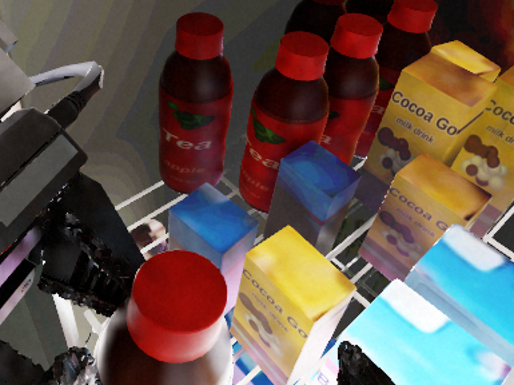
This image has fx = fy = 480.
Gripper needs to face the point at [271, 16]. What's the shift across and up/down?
Right 47 mm, up 0 mm.

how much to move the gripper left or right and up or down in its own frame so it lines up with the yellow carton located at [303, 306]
Right 41 mm, down 84 mm.

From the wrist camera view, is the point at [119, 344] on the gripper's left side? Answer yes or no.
Yes.

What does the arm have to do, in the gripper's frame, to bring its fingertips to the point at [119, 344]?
Left 30 mm, down 48 mm, forward 48 mm.

